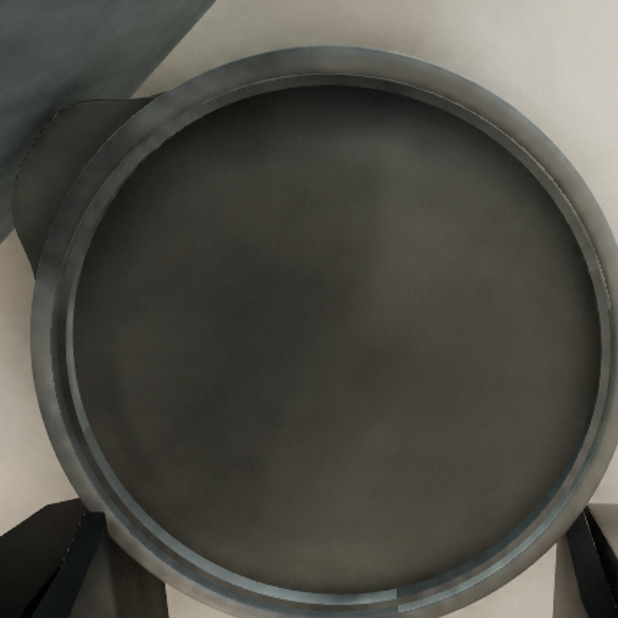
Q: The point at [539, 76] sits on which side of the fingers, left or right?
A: right
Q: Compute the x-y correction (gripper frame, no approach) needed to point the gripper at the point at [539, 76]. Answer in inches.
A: 0.9 to the right; 2.3 up
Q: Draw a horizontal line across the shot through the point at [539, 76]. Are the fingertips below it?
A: yes
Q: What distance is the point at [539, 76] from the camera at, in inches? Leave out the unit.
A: 4.5
